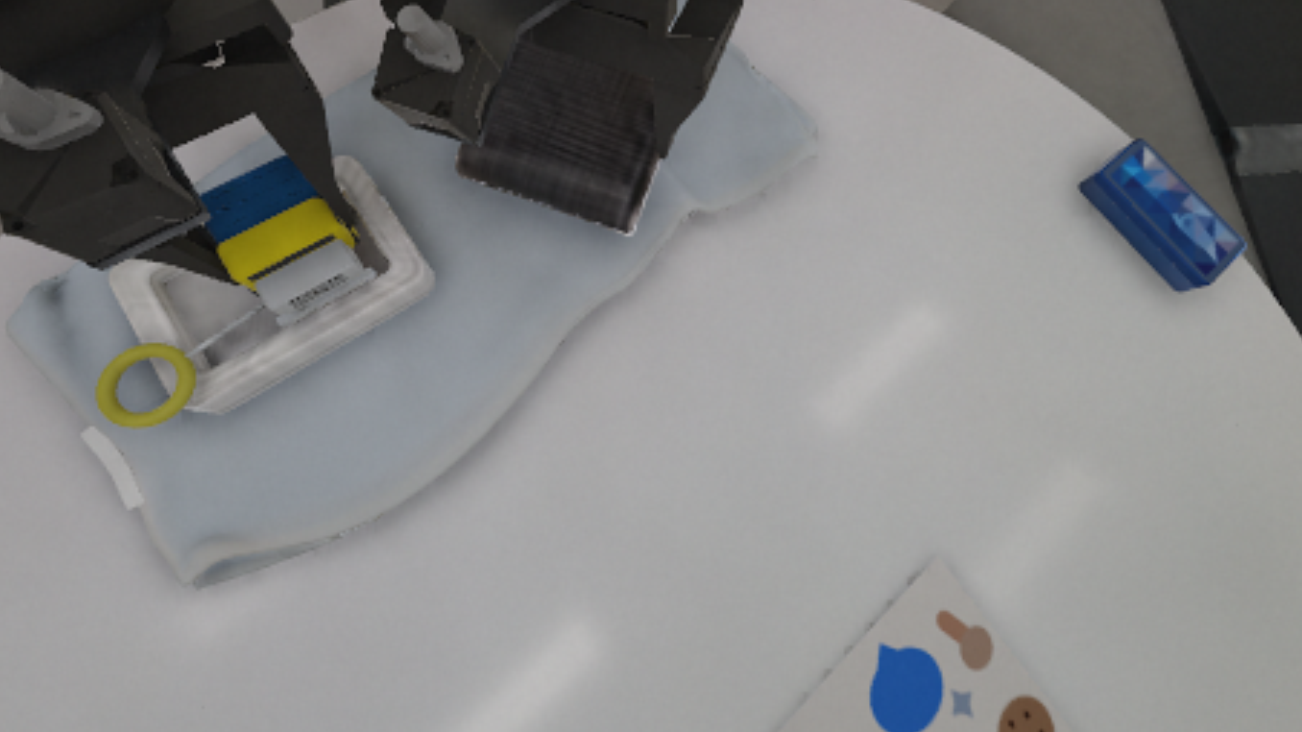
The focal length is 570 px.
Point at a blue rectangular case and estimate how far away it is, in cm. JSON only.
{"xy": [1176, 231], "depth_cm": 34.5}
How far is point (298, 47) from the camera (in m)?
0.325
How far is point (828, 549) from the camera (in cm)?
28.6
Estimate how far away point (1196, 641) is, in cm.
29.8
